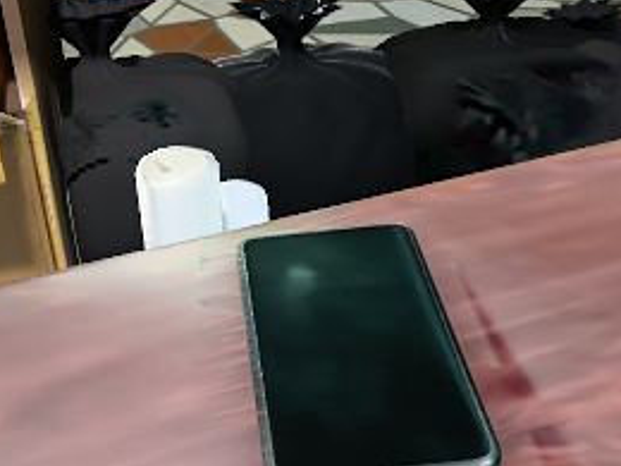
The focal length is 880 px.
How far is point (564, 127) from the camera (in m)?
1.468
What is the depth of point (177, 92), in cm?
137.7
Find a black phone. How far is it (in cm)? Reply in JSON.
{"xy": [337, 311], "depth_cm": 34.3}
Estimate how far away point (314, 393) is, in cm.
30.4
